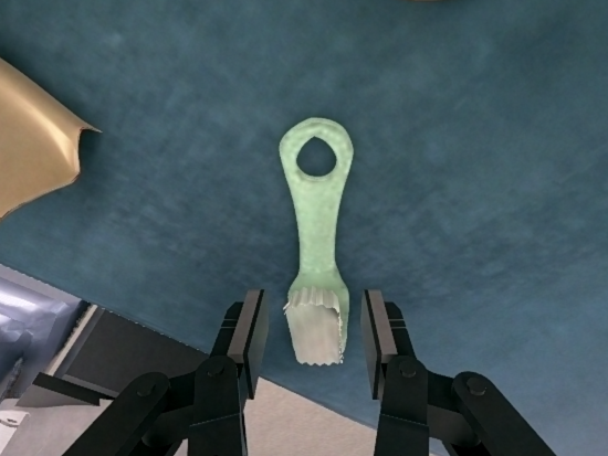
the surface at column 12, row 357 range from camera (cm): 30.8
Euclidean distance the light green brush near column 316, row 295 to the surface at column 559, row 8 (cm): 15.7
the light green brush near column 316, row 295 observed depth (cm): 19.3
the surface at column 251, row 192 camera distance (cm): 16.5
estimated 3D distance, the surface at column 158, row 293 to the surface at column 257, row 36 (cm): 15.2
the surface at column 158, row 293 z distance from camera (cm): 21.1
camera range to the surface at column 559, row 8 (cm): 11.5
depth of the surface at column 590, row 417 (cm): 28.4
